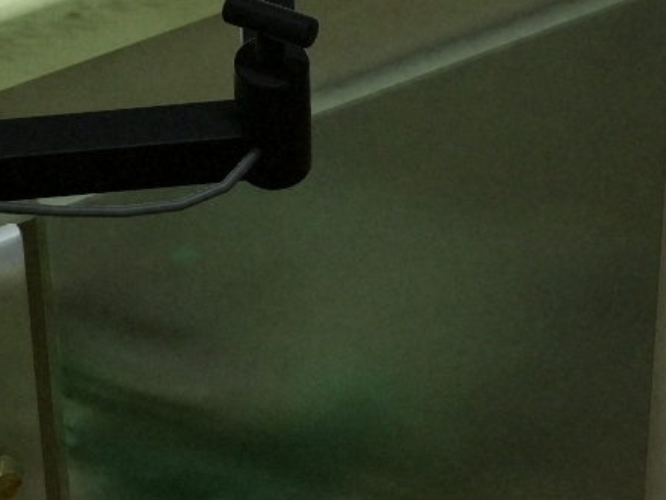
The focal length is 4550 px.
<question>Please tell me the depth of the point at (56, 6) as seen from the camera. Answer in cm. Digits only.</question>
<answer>208</answer>
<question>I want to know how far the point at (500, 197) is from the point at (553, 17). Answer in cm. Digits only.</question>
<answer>12</answer>
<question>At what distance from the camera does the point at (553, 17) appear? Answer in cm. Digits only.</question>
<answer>227</answer>
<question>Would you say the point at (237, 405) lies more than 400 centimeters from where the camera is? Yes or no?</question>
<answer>no</answer>
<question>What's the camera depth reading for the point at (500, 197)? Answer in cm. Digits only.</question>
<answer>234</answer>
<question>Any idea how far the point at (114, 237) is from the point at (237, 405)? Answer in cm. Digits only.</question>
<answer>17</answer>
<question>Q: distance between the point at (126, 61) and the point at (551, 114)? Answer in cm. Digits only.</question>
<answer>26</answer>
